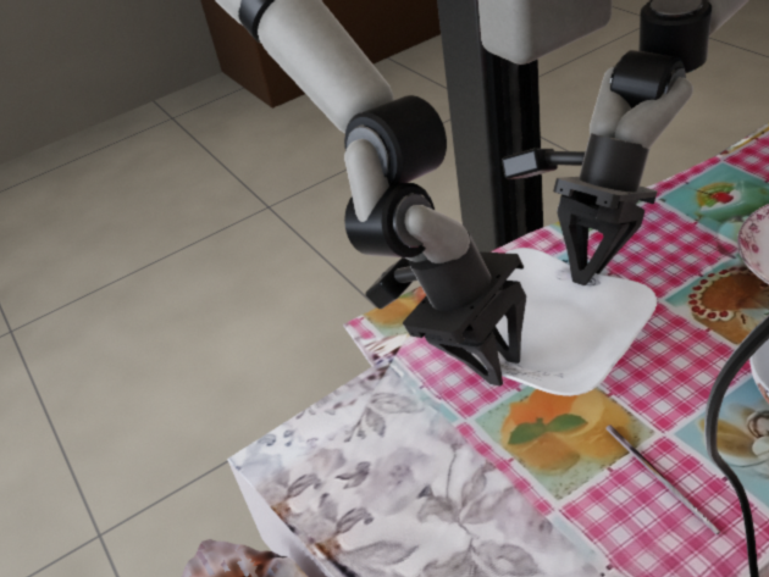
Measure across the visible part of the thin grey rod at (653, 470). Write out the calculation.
Physical size ≈ 12.8 cm
Endpoints: (608, 426), (718, 534)
Size in the image = √((718 − 608)² + (534 − 426)²) = 154 px
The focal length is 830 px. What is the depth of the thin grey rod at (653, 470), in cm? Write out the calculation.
Depth = focal length × physical size / size in the image = 830 × 12.8 / 154 = 69.0 cm
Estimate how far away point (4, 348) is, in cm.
218.4
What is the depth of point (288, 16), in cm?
65.7
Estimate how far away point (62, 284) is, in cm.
235.8
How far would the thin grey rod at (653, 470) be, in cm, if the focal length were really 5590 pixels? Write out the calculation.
Depth = focal length × physical size / size in the image = 5590 × 12.8 / 154 = 464.6 cm
